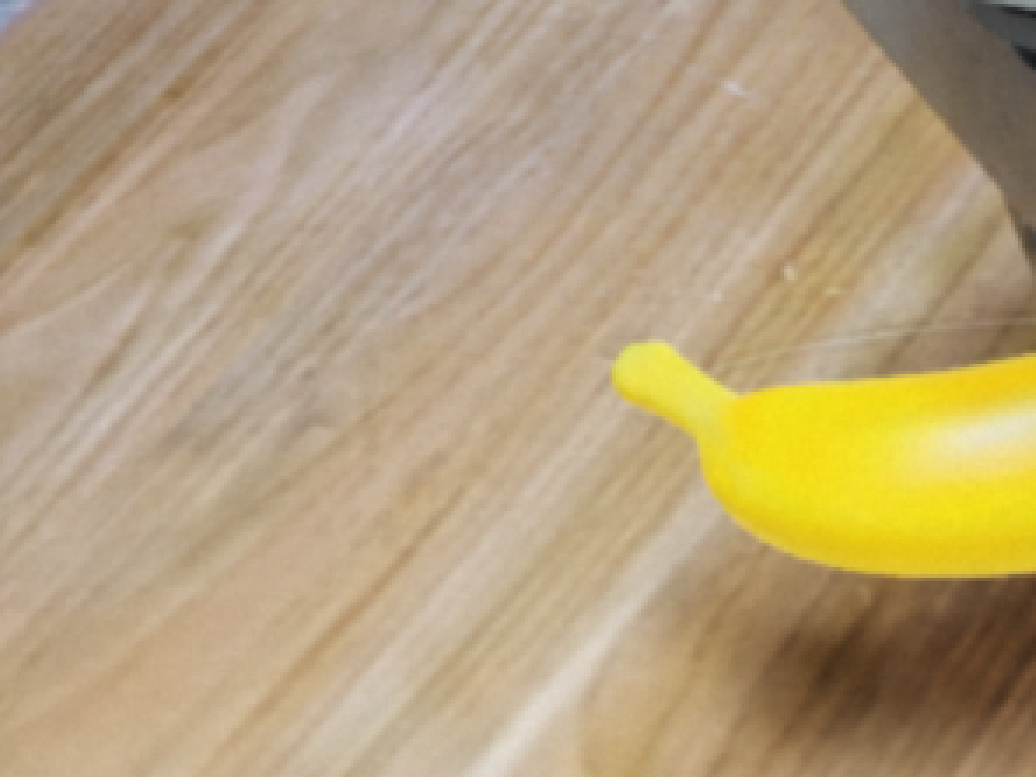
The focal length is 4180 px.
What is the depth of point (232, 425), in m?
0.83
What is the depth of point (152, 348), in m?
0.85
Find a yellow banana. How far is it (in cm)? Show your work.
Pixel: (890, 463)
Edge pixels: (914, 375), (918, 577)
Size in the image = √((918 − 914)² + (577 − 375)²) = 202 px
True size ≈ 3.3 cm
Distance from the camera = focal length × true size ÷ size in the image = 4180 × 3.3 ÷ 202 = 68.3 cm
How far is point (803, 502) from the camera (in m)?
0.69
